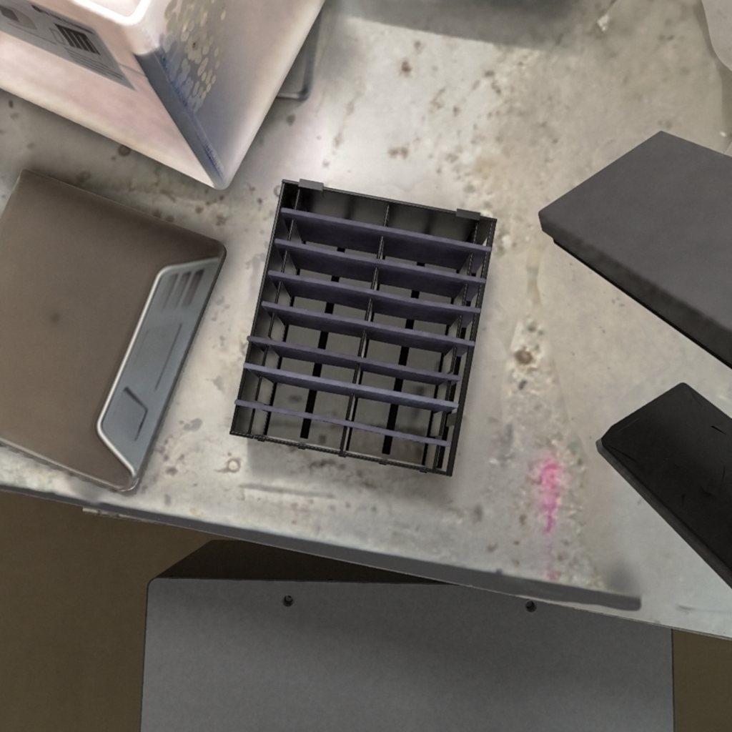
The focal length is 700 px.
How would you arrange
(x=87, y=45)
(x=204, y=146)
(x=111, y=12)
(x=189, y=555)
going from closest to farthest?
(x=111, y=12), (x=87, y=45), (x=204, y=146), (x=189, y=555)

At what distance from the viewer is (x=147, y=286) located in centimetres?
38.9

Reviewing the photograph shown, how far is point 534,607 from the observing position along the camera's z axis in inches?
28.34

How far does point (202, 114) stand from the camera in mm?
324

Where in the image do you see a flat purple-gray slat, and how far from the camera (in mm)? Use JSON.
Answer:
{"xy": [321, 359], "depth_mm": 364}

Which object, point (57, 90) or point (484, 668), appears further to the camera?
point (484, 668)

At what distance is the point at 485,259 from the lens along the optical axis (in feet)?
1.144

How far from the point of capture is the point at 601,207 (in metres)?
0.108

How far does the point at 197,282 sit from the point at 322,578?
0.436 m

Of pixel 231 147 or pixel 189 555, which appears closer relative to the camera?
pixel 231 147

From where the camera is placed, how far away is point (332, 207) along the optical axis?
375mm

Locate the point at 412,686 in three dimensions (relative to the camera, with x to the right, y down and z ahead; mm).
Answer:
(48, 326, 710)

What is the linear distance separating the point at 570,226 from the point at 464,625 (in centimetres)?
67.7

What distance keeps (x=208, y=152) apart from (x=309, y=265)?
7.7 cm

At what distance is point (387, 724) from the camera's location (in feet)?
2.316

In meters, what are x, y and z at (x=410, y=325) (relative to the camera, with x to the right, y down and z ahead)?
(0.025, -0.023, 0.392)

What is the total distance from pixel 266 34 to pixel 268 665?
59.6cm

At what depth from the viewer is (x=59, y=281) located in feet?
1.281
